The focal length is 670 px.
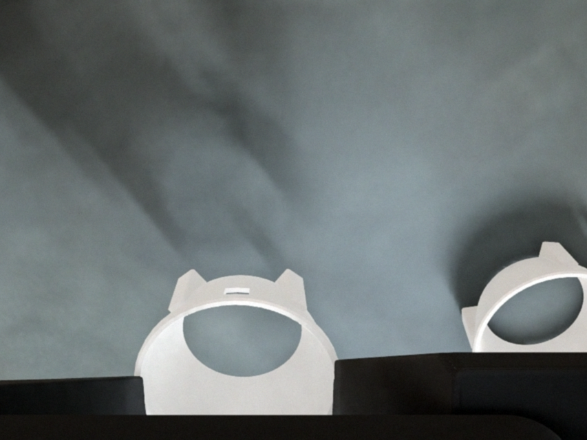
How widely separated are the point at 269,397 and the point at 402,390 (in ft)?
0.255

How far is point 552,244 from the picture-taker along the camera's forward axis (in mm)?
162

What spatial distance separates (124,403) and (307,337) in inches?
1.69

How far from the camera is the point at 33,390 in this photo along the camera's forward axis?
75 mm

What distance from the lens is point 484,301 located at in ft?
0.525

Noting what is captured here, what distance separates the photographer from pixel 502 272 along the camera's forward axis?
16.4 cm

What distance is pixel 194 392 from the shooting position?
140 mm

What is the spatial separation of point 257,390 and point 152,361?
2.7cm

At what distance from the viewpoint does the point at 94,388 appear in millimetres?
95

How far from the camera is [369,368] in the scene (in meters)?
0.086

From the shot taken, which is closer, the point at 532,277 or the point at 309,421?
the point at 309,421

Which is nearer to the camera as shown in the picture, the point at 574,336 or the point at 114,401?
the point at 114,401

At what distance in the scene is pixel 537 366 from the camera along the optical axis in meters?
0.053

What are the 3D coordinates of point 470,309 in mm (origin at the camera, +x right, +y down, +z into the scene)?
(44, 23, 170)

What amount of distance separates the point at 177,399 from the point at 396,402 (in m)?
0.075

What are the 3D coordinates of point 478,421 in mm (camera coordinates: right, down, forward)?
(14, 15, 51)

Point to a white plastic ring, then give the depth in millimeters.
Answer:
(296,380), 141 millimeters

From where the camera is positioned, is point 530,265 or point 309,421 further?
point 530,265
